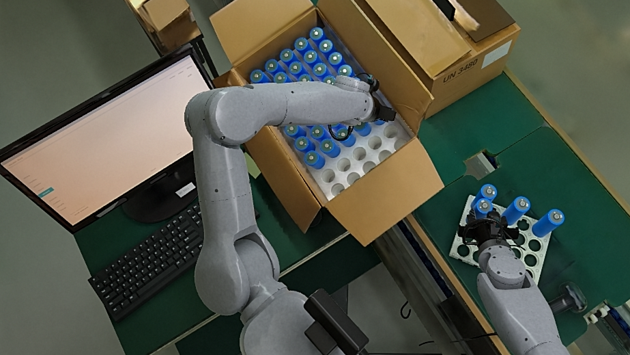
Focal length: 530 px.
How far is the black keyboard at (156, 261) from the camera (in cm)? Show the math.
True size ≈ 14.7 cm
Opposite edges: (142, 240), (172, 283)
Size in the image = √((172 - 142)² + (283 - 240)²) = 52 px
Distance from the camera = focal length × true size / size in the image = 530 × 14.7 / 52 = 149.8 cm
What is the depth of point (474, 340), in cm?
162.6
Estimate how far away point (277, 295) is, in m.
0.907
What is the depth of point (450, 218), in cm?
144.6
